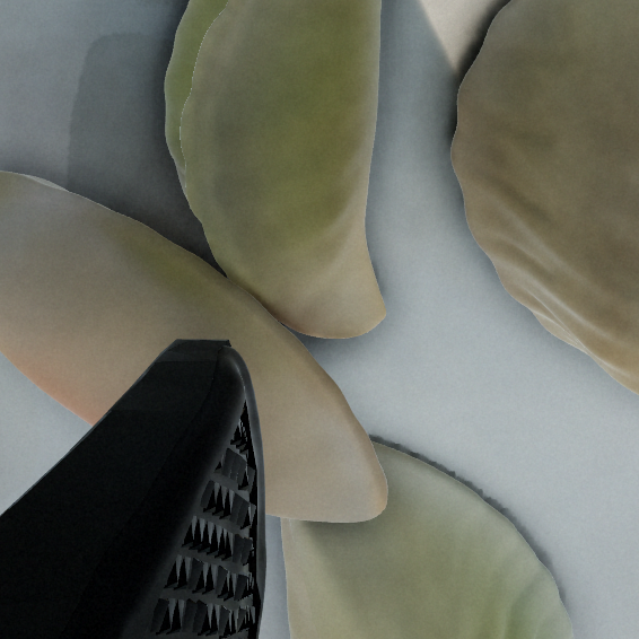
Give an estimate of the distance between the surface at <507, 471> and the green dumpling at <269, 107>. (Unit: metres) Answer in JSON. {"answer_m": 0.060}
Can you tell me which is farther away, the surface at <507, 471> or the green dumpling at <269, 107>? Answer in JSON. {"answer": "surface at <507, 471>"}
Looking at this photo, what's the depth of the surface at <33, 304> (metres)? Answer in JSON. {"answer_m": 0.110}
